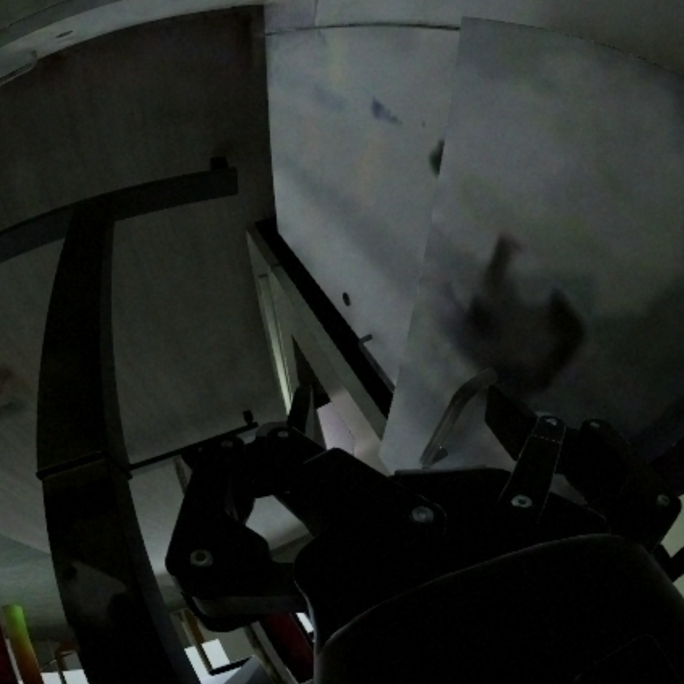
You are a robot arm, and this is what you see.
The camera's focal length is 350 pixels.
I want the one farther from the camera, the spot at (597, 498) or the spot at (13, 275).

the spot at (13, 275)

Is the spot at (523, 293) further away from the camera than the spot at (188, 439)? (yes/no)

no

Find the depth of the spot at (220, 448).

10.3 cm

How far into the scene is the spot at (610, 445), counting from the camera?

9.4 cm

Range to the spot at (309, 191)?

51.4 cm

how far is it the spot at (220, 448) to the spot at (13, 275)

87.6 cm

